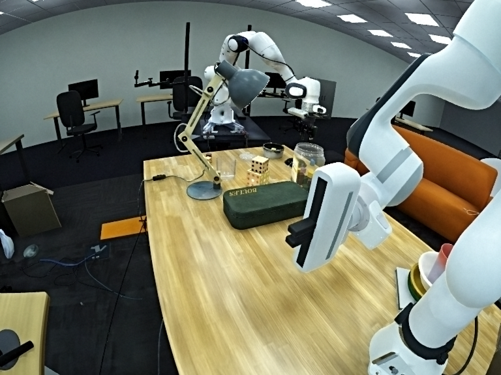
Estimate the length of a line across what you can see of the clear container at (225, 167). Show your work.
True size ≈ 8.3 cm
Edges: (216, 167), (235, 167)
Size in pixels = 235 − 216 = 19 px
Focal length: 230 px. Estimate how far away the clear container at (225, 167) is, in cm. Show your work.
Distance from the camera = focal length × true size / size in pixels = 230 × 8.3 / 19 = 100.5 cm
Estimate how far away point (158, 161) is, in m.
1.164
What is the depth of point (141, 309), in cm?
110.9
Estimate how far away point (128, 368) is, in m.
0.771
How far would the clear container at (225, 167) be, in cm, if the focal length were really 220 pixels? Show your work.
Distance from the camera = focal length × true size / size in pixels = 220 × 8.3 / 19 = 96.1 cm
